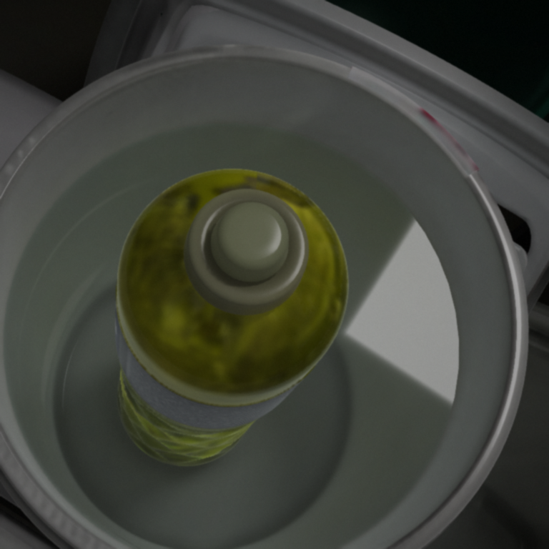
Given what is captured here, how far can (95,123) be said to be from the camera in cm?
33.3

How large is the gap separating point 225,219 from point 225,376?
1.68 inches

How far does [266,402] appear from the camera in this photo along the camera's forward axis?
298 mm

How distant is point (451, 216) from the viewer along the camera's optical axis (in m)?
0.348

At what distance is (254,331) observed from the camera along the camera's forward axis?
26.1 centimetres

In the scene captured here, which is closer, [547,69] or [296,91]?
[296,91]

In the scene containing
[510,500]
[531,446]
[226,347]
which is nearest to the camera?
[226,347]

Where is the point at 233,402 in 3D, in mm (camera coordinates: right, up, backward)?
(-11, -33, -286)

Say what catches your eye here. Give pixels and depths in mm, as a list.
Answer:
- bottle cap [256,233]: 245 mm

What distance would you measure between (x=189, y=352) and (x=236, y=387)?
0.052 ft

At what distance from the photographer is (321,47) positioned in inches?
23.91

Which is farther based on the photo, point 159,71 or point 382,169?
point 382,169

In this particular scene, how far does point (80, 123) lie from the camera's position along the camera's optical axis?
0.326 metres

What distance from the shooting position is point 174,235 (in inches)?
10.42

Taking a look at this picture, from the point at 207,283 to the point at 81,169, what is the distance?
4.70 inches

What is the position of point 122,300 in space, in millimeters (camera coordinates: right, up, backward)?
(-38, -7, -274)

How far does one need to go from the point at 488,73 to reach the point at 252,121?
1.340 feet

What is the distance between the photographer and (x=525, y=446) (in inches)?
43.44
